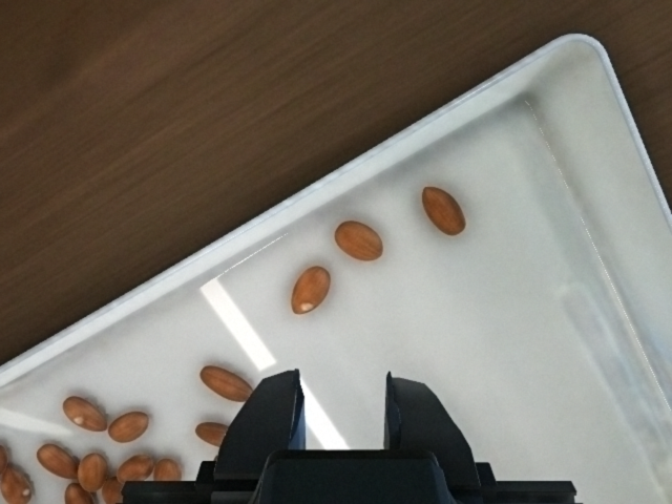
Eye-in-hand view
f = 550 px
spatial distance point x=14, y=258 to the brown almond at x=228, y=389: 9.7 centimeters
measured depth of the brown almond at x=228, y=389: 22.1 centimeters
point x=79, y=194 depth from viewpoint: 20.4 centimeters
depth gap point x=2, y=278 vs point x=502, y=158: 3.0 centimeters
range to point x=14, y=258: 21.5 centimeters
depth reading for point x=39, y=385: 23.3 centimeters
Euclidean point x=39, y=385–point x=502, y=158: 20.6 centimeters
